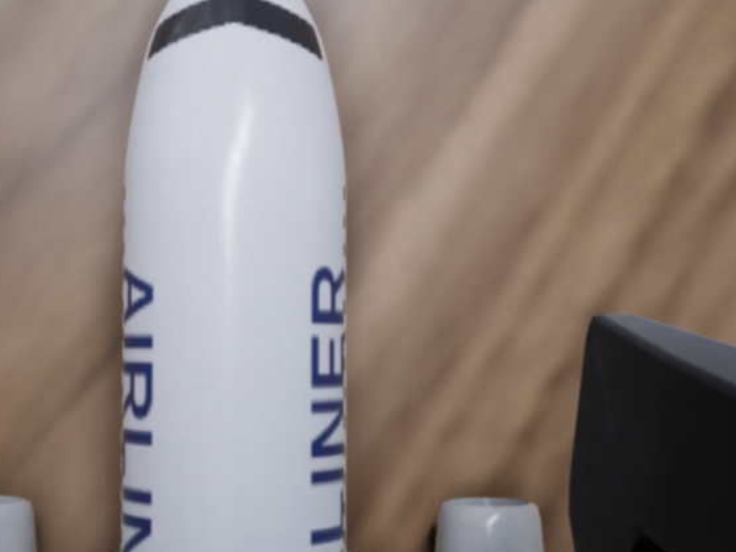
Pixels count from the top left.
How distant is the toy airplane from the gripper fingertips? A rough figure will do. Answer: 2 cm.
how far away is the point at column 229, row 67 from the camera in this shot
A rough figure will do. Answer: 12 cm.
